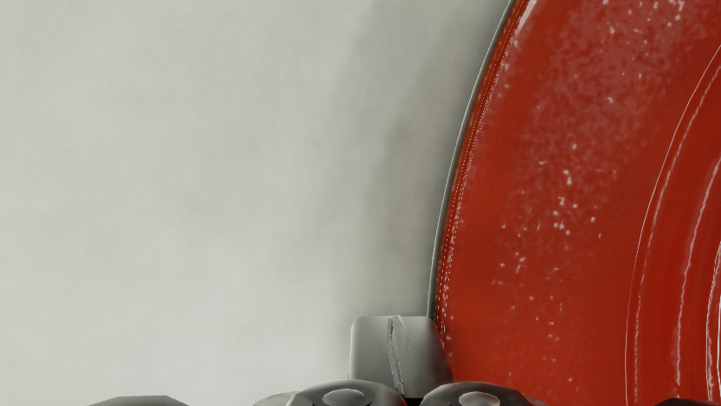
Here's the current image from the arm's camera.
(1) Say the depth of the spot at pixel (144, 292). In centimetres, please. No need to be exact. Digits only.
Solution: 15
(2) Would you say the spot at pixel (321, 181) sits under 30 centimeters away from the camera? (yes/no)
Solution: Yes.
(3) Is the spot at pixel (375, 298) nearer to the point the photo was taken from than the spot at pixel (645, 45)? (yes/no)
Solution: No.
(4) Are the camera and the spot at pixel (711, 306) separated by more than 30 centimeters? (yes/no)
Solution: No.
